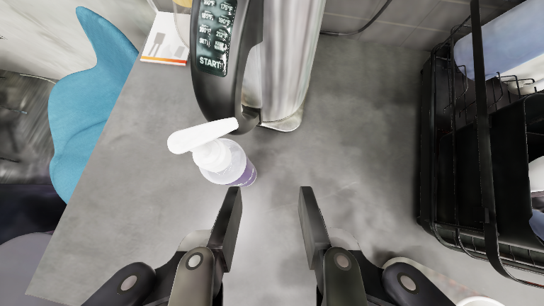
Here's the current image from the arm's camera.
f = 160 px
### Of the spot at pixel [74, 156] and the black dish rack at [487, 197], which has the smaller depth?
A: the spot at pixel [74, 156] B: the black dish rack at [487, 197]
B

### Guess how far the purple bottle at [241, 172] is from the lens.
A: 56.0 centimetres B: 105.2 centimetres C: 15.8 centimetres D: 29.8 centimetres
C

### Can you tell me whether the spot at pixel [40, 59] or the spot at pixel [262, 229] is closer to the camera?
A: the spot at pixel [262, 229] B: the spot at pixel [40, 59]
A

